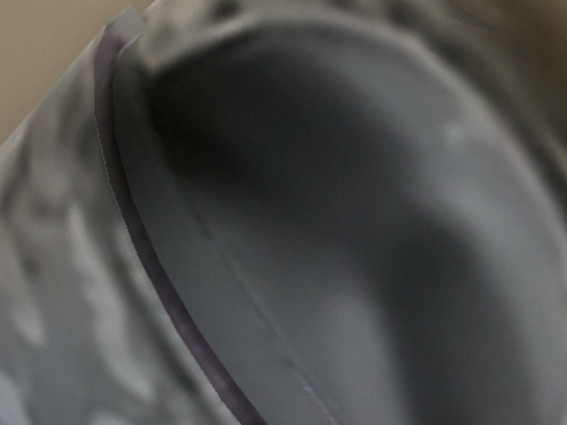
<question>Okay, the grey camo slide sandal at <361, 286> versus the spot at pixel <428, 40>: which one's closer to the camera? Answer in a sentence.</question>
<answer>Comparing how far the grey camo slide sandal at <361, 286> and the spot at pixel <428, 40> are from the camera, the nearer is the spot at pixel <428, 40>.</answer>
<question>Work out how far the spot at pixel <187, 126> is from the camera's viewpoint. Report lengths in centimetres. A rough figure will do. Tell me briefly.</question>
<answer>The spot at pixel <187, 126> is at a depth of 19cm.</answer>
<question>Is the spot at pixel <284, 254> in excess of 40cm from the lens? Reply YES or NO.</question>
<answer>NO.</answer>
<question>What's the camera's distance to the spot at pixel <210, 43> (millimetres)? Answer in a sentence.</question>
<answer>The z-distance from the camera to the spot at pixel <210, 43> is 174mm.</answer>
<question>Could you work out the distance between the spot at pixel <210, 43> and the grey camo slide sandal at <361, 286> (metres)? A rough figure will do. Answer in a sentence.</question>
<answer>The direct distance between the spot at pixel <210, 43> and the grey camo slide sandal at <361, 286> works out to 0.05m.</answer>
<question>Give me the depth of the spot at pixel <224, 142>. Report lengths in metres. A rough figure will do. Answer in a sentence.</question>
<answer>The camera sees the spot at pixel <224, 142> at a depth of 0.19m.</answer>
